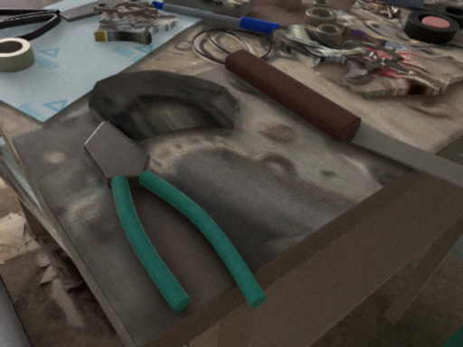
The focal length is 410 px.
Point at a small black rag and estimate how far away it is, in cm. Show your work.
Position in the image: (157, 92)
Edge pixels: (90, 111), (232, 95)
Apparent size = √((232 − 90)² + (111 − 95)²) = 143 px
Actual size ≈ 10.9 cm
Distance from the camera = focal length × actual size / apparent size = 410 × 10.9 / 143 = 31.3 cm
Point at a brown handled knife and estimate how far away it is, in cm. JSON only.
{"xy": [332, 113], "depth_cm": 30.2}
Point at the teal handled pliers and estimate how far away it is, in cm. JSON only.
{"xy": [101, 145], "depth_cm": 26.4}
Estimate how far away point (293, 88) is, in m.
0.323
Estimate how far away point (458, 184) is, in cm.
27.3
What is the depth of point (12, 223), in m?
1.268
